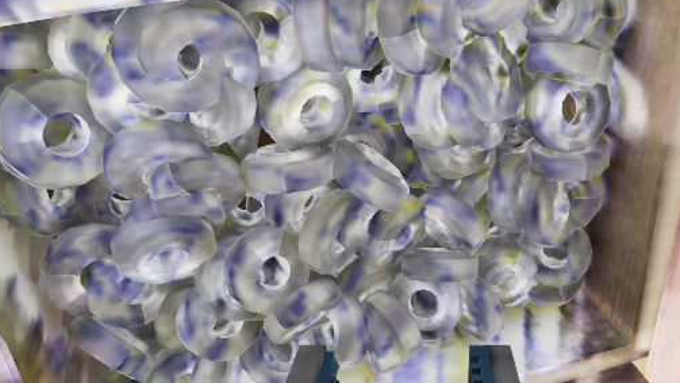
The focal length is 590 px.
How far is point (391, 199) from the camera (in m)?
0.142
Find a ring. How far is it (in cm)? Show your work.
Pixel: (80, 149)
Edges: (55, 73), (55, 187)
Apparent span = 187 - 73 = 114 px
Real span: about 2.2 cm
Depth = focal length * real span / apparent span = 590 * 2.2 / 114 = 11.4 cm
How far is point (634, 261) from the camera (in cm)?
16.2
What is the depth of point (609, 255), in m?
0.175
